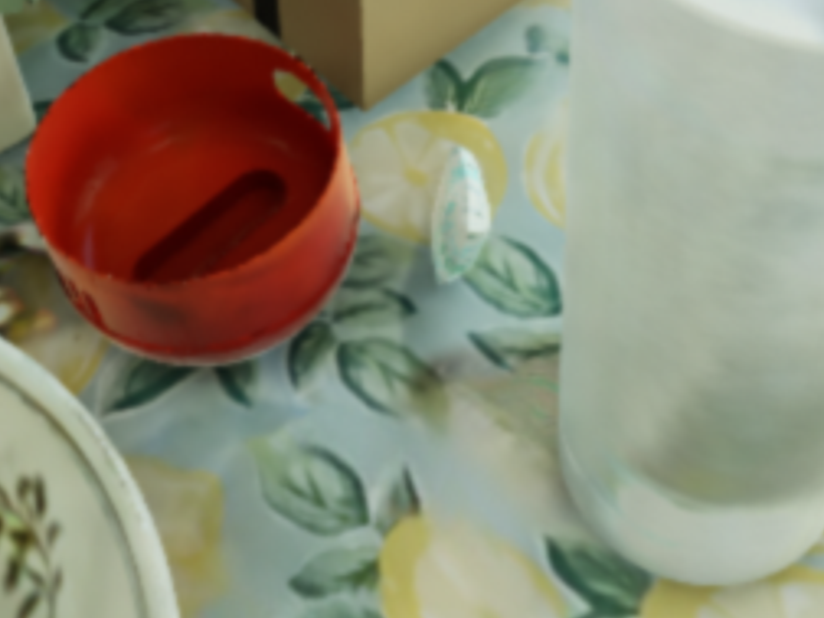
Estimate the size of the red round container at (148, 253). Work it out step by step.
True size ≈ 13.4 cm
Edge pixels: (148, 42), (242, 359)
Size in the image = √((242 − 148)² + (359 − 42)²) = 331 px
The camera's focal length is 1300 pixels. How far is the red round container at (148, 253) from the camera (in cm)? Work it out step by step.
Distance = focal length × true size / size in the image = 1300 × 13.4 / 331 = 52.6 cm
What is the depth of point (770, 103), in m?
0.244
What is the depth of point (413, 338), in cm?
51.0
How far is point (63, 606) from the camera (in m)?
0.419
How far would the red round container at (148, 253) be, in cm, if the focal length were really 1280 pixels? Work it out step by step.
Distance = focal length × true size / size in the image = 1280 × 13.4 / 331 = 51.8 cm
